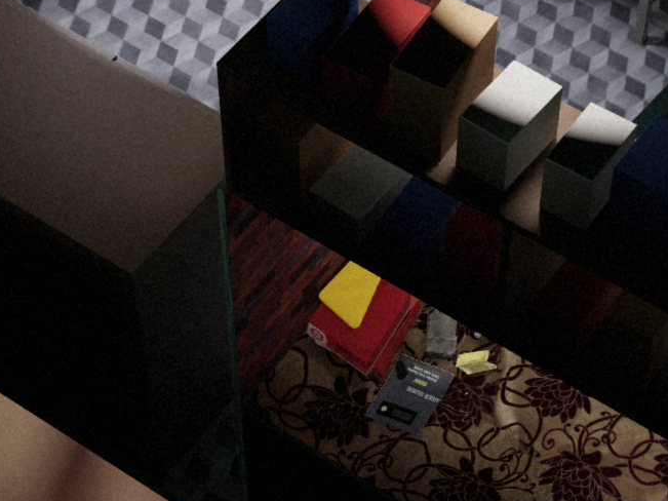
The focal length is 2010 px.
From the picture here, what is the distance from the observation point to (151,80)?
468.8 centimetres

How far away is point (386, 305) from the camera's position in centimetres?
445.0

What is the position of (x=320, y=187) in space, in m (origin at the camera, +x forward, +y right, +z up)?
(3.695, -0.025, 0.116)

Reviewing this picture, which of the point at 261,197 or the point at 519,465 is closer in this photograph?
the point at 261,197

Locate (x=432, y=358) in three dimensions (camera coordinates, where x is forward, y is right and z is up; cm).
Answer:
(449.8, 22.1, -24.3)

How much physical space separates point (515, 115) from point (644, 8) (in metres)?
2.68

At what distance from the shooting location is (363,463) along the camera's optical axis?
14.221 ft

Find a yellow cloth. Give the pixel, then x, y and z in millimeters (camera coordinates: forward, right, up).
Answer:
[347, 297], at (4432, 29, -103)

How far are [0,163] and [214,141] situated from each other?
483 mm

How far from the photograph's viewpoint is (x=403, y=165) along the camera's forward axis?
3.39m

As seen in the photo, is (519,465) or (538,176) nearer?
(538,176)

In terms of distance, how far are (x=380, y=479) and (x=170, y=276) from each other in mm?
666

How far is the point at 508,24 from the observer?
6.02 meters

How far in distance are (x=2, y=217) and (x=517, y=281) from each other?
1.50 metres

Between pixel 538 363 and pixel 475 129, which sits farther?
pixel 538 363

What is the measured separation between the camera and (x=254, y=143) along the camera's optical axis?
3688 mm

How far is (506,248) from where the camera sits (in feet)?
11.06

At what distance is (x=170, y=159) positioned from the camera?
453.7 cm

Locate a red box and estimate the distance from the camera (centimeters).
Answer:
[386, 303], 445.4 centimeters

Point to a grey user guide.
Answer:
(403,399)
